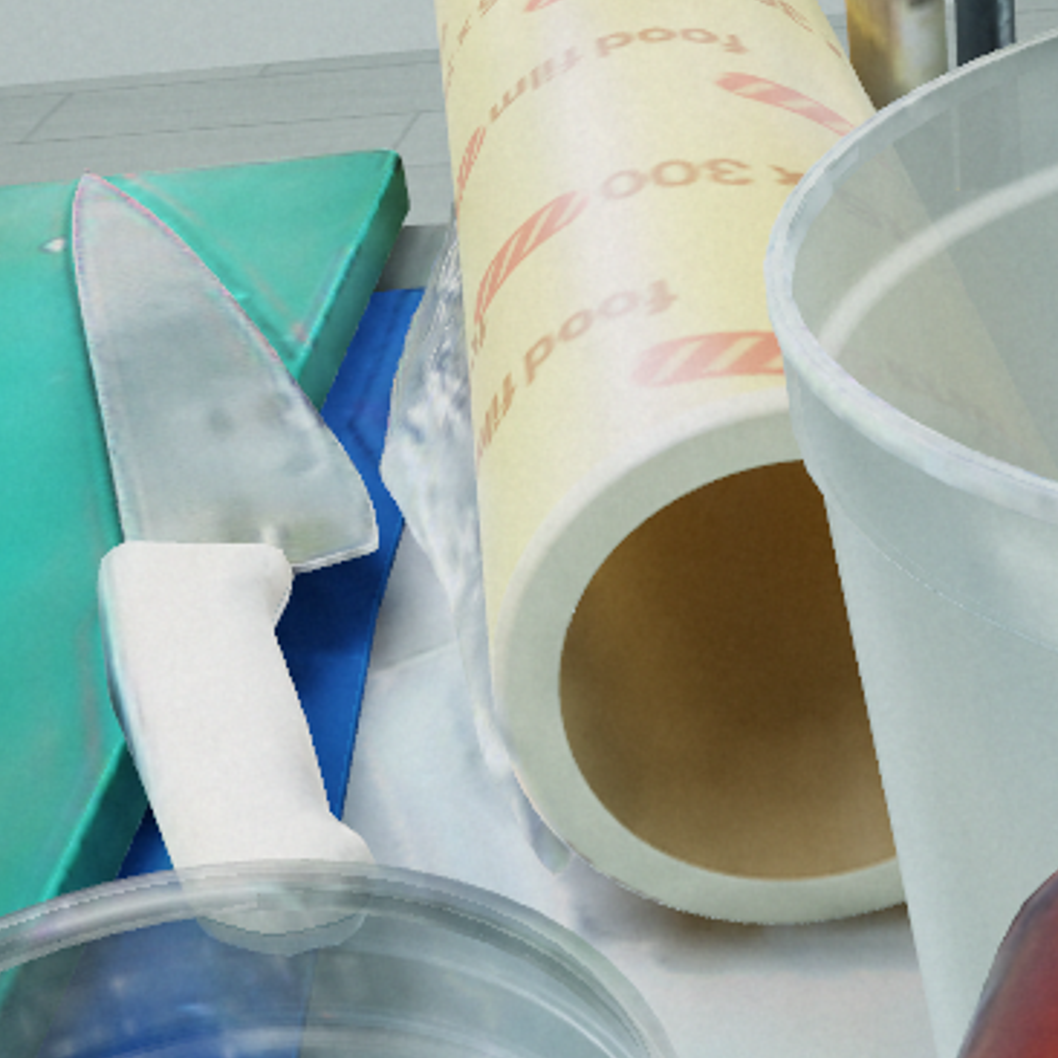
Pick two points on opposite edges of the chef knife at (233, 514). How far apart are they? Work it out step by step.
Real size ≈ 5.6 cm
Edge pixels: (121, 523), (372, 505)
Size in pixels = √((372 − 121)² + (523 − 505)²) = 252 px
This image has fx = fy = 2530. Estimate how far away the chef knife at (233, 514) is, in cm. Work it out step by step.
Depth = focal length × real size / size in pixels = 2530 × 5.6 / 252 = 56.2 cm
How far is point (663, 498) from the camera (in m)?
0.398
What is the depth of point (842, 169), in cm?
33.3
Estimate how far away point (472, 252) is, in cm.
54.0
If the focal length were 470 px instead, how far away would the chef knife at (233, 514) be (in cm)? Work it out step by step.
Depth = focal length × real size / size in pixels = 470 × 5.6 / 252 = 10.4 cm
